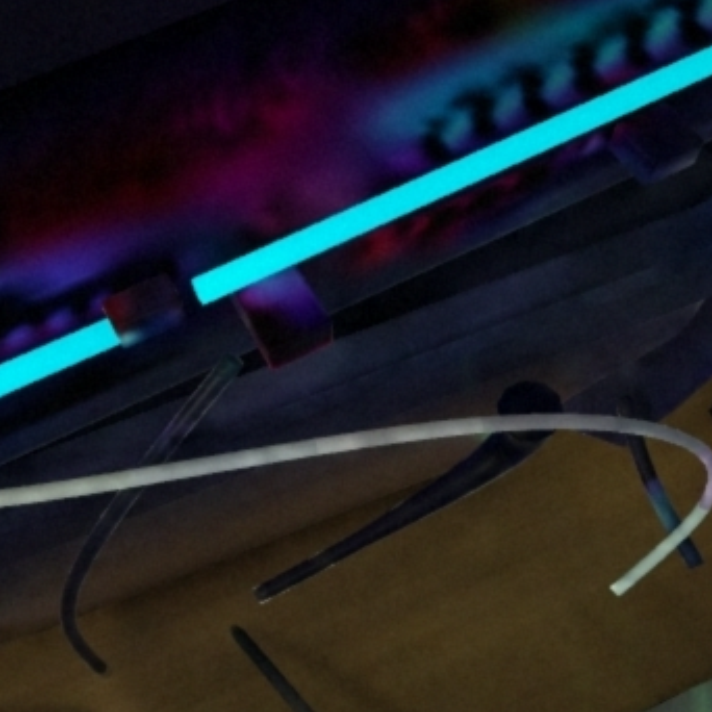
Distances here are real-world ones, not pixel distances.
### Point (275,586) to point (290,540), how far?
roughly 15.4 centimeters

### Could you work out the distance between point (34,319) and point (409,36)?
roughly 11.2 centimeters

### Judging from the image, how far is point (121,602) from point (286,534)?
roughly 7.8 centimeters

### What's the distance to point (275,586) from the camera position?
roughly 25.5 centimeters

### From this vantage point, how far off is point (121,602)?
roughly 39.1 centimeters

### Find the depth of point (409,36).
roughly 22.7 centimeters

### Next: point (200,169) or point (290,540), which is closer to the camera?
point (200,169)

